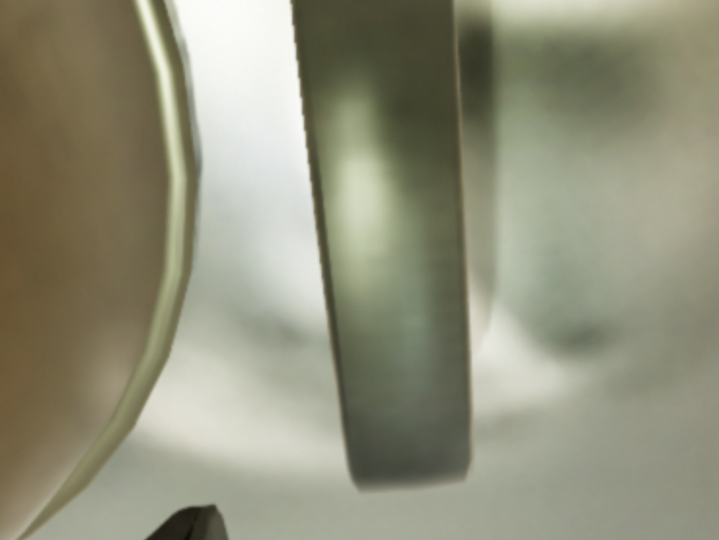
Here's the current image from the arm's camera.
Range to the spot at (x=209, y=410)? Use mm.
208 mm.

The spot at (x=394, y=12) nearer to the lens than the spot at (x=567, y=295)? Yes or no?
Yes.

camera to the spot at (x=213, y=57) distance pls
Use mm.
174 mm.

